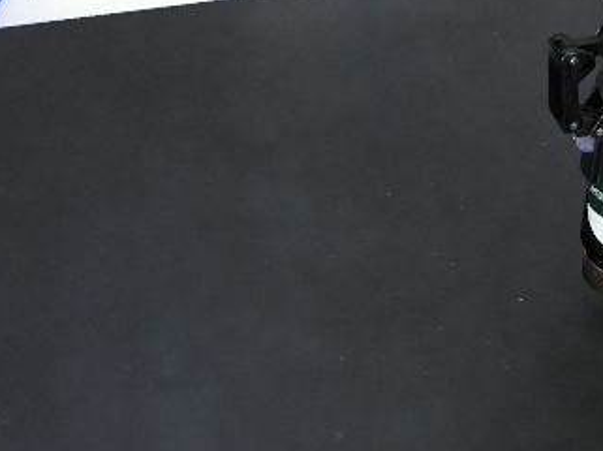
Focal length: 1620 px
distance from camera to the point at column 282, row 162: 1.26 meters.
distance from camera to the point at column 153, row 303: 1.12 meters.
distance from camera to the point at column 181, row 31: 1.43 meters.
distance from camera to the point at column 121, row 38: 1.41 meters.
distance from camera to the point at column 185, row 6: 1.46 meters.
distance from camera to the point at column 83, row 403: 1.03 meters.
